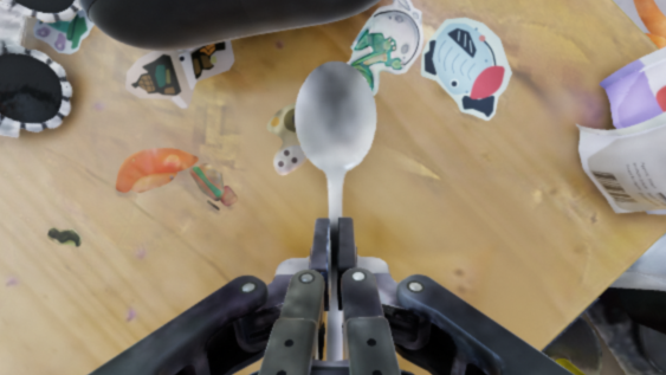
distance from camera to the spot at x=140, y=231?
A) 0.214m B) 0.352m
A
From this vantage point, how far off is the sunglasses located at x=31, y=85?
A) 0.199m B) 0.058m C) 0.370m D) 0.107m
A
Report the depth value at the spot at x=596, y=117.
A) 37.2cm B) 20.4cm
B
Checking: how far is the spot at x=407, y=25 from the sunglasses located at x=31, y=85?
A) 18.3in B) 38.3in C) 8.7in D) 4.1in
C
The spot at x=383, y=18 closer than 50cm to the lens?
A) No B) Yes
B
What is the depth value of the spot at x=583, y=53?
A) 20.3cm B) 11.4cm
A
